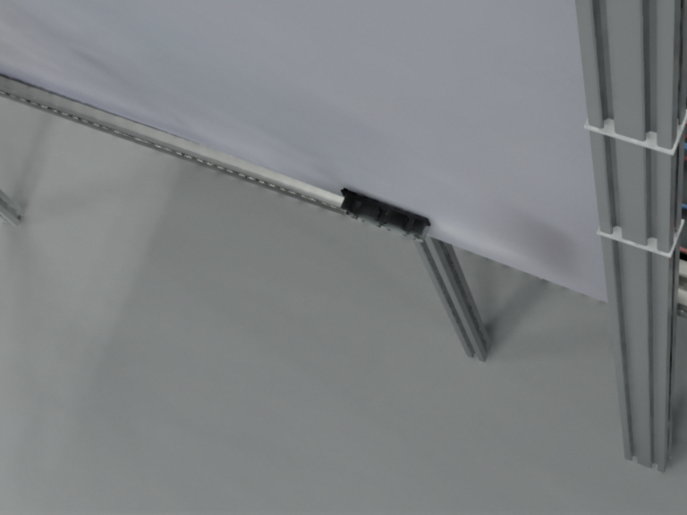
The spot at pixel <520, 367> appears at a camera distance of 2.24 m.
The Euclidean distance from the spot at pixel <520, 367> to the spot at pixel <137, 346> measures 0.61 m.
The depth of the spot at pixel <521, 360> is 2.24 m.
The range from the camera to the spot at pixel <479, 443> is 2.21 m.
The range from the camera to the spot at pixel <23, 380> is 2.39 m.
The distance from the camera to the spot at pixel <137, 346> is 2.37 m.
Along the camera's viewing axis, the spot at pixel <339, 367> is 2.29 m out.
